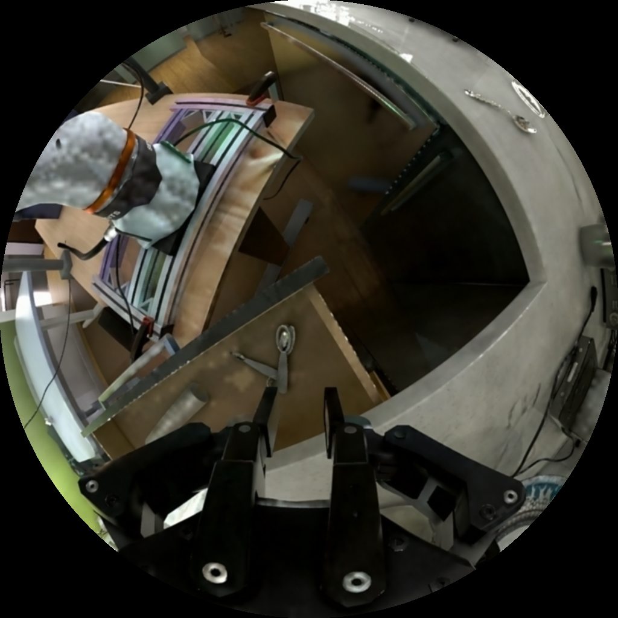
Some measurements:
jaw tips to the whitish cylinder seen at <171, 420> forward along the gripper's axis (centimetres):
20.6
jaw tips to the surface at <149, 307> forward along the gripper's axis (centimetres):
21.1
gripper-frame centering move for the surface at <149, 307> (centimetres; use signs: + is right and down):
[-29.3, -3.4]
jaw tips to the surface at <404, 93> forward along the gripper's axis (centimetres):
11.0
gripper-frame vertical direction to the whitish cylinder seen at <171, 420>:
down
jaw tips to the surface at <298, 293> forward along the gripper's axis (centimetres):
23.5
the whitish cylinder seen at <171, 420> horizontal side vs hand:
left
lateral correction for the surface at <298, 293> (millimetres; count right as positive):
-12
